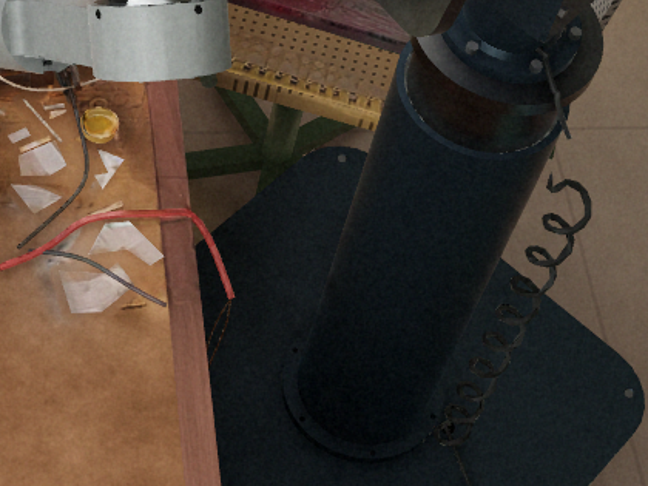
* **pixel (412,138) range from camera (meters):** 1.35
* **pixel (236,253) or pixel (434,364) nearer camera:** pixel (434,364)
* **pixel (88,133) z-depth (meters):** 1.33
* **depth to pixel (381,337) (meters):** 1.59
